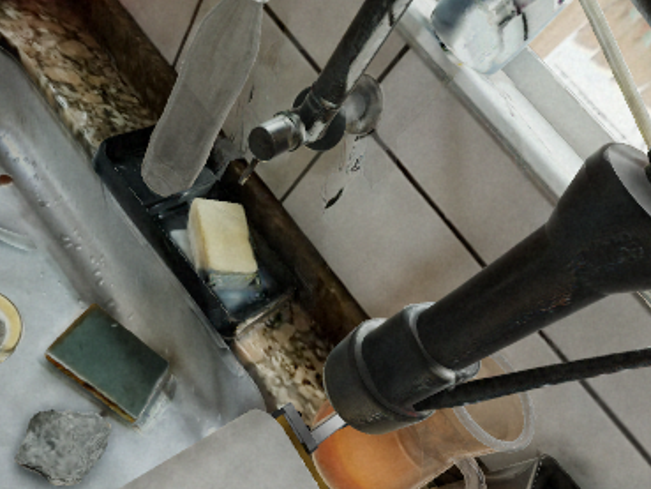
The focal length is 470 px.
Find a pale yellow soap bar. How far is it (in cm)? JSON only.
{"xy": [219, 228], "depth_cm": 47.5}
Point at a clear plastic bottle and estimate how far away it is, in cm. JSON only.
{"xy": [182, 145], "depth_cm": 44.2}
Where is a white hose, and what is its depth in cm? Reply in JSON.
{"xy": [607, 39], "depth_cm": 22.8}
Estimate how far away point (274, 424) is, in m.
0.228
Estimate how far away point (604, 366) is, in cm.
13.7
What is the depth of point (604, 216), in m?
0.119
